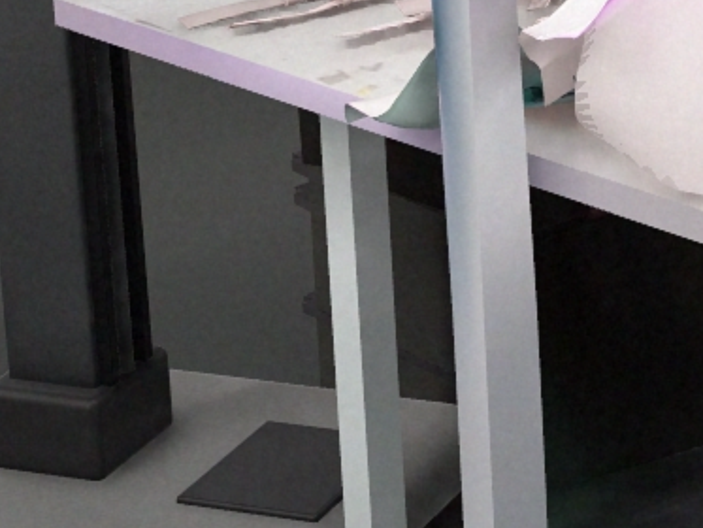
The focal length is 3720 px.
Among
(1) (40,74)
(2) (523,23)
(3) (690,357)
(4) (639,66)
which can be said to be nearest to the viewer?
(4) (639,66)

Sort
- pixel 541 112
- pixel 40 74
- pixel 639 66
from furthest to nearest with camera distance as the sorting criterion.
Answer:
pixel 40 74 → pixel 541 112 → pixel 639 66

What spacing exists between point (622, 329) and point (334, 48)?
3.428 ft

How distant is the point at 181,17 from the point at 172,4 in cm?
6.9

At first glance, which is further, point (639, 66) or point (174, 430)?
point (174, 430)

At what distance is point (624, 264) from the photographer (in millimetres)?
3997

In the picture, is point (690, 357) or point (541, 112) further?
point (690, 357)

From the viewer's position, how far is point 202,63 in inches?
121.19

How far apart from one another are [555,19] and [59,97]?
92.1 centimetres

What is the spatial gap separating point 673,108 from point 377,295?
73.4 centimetres

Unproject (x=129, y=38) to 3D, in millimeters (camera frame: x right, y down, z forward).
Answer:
(-189, -191, 3158)

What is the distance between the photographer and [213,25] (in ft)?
10.26

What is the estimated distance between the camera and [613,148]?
269.6 centimetres

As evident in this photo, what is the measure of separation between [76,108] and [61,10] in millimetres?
291

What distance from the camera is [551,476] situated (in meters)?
4.01

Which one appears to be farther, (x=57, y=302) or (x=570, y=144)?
(x=57, y=302)

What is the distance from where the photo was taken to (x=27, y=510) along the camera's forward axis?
3552 millimetres

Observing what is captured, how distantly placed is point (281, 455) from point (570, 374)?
478mm

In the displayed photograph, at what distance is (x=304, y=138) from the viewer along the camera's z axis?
415.1 centimetres

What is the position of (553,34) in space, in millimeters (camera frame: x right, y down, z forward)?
(143, -162, 2641)

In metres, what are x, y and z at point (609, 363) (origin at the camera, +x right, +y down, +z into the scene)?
(0.278, 0.106, 4.014)

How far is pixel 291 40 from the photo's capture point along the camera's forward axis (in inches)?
120.97

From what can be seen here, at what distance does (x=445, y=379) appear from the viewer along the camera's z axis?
405.5 centimetres
